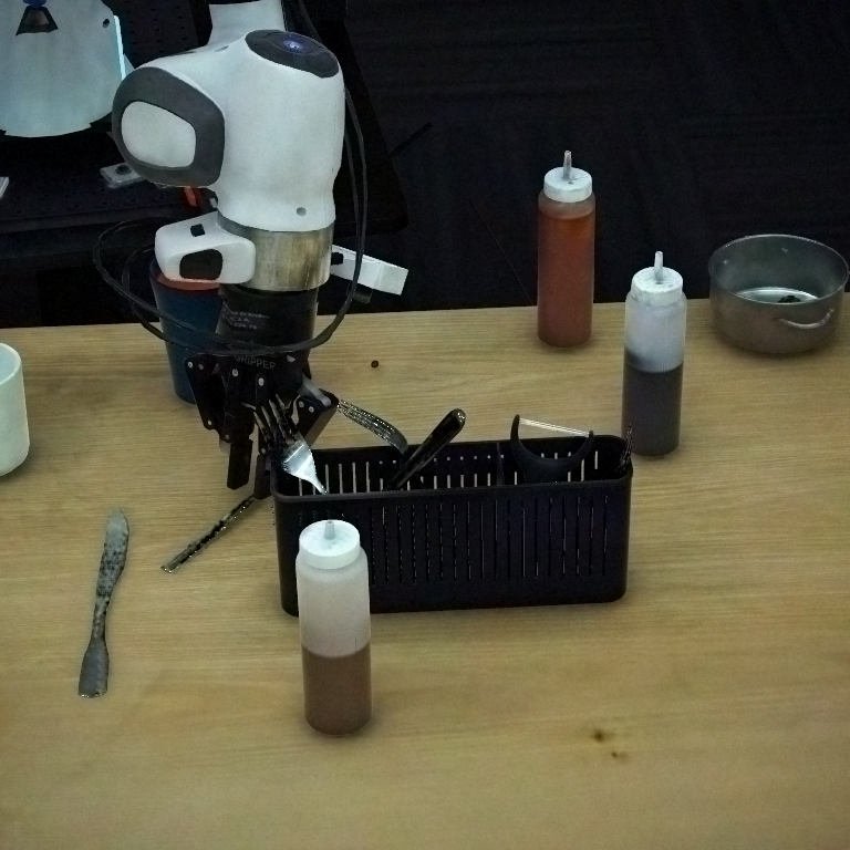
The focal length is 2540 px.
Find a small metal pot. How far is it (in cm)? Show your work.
Location: (752, 260)
Endpoints: (709, 293), (844, 293)
Size in pixels = 844 − 709 = 135 px
True size ≈ 11.3 cm
Distance from the camera = focal length × true size / size in pixels = 2540 × 11.3 / 135 = 212.6 cm
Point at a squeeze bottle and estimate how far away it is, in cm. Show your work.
Location: (656, 352)
Endpoints: (623, 372), (682, 374)
Size in pixels = √((682 − 623)² + (374 − 372)²) = 59 px
True size ≈ 4.7 cm
Distance from the camera = focal length × true size / size in pixels = 2540 × 4.7 / 59 = 202.3 cm
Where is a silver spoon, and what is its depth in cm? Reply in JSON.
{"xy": [225, 521], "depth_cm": 195.8}
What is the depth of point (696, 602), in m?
1.873
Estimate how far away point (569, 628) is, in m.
1.850
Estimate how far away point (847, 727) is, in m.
1.751
